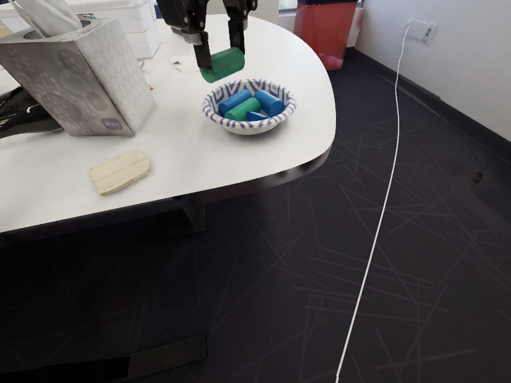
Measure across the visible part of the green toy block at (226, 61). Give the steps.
Real size ≈ 6.5 cm
Edges: (201, 73), (243, 54)
Apparent size = √((243 − 201)² + (73 − 54)²) = 46 px
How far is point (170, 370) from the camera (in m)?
0.692
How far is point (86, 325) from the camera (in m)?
0.788
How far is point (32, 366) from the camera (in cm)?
71.5
